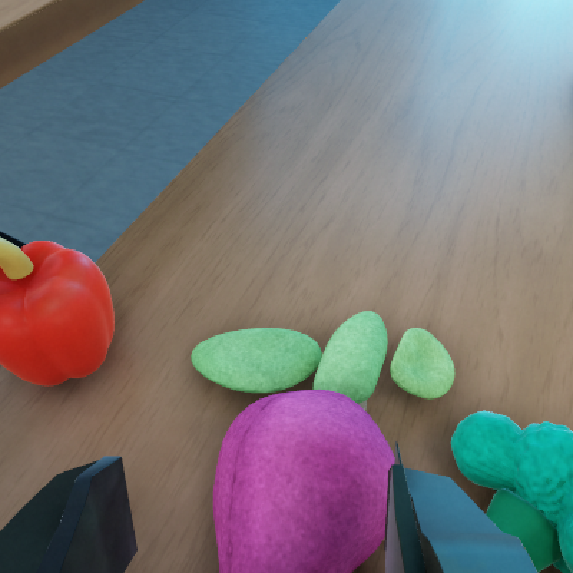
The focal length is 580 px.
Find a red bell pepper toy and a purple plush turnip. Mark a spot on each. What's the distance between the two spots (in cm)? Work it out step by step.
Red bell pepper toy: pixel (69, 334), depth ≈ 18.9 cm
Purple plush turnip: pixel (311, 517), depth ≈ 14.8 cm
Difference in the image plane ≈ 9.1 cm
Depth difference = 18.9 - 14.8 = 4.1 cm
Total distance = sqrt(difference in the image plane^2 + depth difference^2) = sqrt(9.1^2 + 4.1^2) = 10.0 cm
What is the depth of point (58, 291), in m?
0.185
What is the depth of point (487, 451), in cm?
17.3
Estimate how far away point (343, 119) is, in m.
0.354
